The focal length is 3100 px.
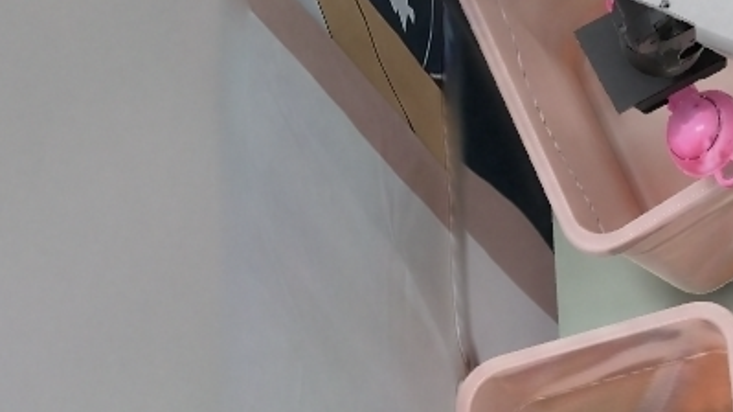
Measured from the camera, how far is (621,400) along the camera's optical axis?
2250 millimetres

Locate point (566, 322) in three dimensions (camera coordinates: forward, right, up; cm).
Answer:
(240.9, 15.6, -9.1)

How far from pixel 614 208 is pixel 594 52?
270 mm

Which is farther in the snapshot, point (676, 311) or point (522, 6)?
point (522, 6)

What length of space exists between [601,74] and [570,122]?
290 millimetres

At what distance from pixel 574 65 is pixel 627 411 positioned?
347 mm

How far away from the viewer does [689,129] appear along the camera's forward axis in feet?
6.957

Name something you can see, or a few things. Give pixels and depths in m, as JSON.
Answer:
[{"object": "pink egg separator", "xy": [704, 140], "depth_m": 2.116}]

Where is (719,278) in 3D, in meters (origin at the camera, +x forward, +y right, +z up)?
(2.332, 0.266, -0.055)

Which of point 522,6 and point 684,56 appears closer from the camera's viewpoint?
point 684,56

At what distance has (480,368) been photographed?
2223 millimetres

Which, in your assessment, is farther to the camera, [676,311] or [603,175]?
[603,175]

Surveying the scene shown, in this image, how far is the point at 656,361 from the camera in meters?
2.205

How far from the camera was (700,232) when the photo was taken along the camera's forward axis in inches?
88.91

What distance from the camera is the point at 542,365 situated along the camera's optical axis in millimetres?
2208

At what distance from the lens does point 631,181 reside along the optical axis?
2425 mm

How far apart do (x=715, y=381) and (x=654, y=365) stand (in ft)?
0.166

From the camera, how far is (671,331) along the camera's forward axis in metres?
2.170
